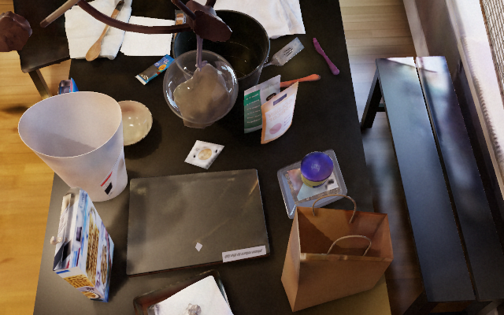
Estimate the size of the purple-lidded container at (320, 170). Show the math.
True span ≈ 9.2 cm
Edge pixels: (300, 166), (333, 166)
Apparent span = 333 - 300 = 33 px
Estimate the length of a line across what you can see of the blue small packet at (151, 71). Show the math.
True span ≈ 13.6 cm
Edge pixels: (140, 80), (171, 57)
Apparent span = sqrt((171 - 140)^2 + (80 - 57)^2) = 39 px
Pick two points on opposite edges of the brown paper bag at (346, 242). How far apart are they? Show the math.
True span ≈ 28.5 cm
Edge pixels: (285, 261), (389, 230)
Apparent span = sqrt((389 - 285)^2 + (261 - 230)^2) = 109 px
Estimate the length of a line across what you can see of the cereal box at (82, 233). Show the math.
True span ≈ 24.9 cm
Edge pixels: (77, 289), (87, 192)
Apparent span = sqrt((87 - 77)^2 + (289 - 192)^2) = 98 px
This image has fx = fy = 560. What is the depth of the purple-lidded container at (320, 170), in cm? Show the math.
Depth = focal length * true span / apparent span = 560 * 9.2 / 33 = 156.1 cm
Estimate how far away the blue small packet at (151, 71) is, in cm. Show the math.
Depth = focal length * true span / apparent span = 560 * 13.6 / 39 = 195.3 cm
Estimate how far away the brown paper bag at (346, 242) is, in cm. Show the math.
Depth = focal length * true span / apparent span = 560 * 28.5 / 109 = 146.4 cm
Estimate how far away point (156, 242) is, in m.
1.570
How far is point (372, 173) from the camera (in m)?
2.565
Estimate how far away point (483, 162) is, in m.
2.199
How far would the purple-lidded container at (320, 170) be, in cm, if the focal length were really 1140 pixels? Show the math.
Depth = focal length * true span / apparent span = 1140 * 9.2 / 33 = 317.8 cm
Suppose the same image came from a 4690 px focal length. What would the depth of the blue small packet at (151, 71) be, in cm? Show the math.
Depth = focal length * true span / apparent span = 4690 * 13.6 / 39 = 1635.5 cm
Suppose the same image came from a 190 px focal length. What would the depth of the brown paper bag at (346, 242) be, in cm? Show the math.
Depth = focal length * true span / apparent span = 190 * 28.5 / 109 = 49.7 cm
